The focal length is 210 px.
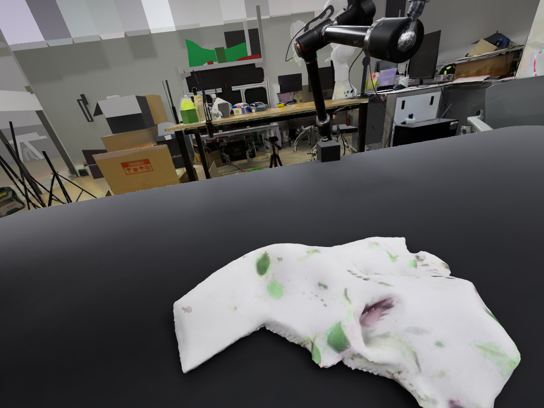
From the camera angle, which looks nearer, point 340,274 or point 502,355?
point 502,355

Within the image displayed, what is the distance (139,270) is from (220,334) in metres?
0.144

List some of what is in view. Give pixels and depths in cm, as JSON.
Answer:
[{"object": "white cloth", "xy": [367, 292], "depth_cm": 13.2}]

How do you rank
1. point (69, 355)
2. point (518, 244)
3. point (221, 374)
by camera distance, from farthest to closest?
point (518, 244) → point (69, 355) → point (221, 374)

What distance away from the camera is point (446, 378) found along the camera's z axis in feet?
0.312

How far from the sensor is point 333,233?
0.252 metres

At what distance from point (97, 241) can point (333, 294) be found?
0.339 m

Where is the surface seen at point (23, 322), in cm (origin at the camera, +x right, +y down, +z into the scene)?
(-22.5, 10.8, 19.1)

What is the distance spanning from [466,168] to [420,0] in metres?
0.312

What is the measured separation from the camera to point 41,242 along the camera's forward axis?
0.325m

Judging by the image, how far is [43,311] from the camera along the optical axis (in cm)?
19.9

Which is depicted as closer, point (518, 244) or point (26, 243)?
point (518, 244)

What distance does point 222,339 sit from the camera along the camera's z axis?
0.142m

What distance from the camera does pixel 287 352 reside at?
14.0 centimetres

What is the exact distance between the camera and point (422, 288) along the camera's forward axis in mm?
119

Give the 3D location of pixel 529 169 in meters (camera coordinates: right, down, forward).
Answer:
(0.400, -0.052, 0.336)

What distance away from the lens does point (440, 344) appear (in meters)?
0.100

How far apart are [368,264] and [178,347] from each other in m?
0.151
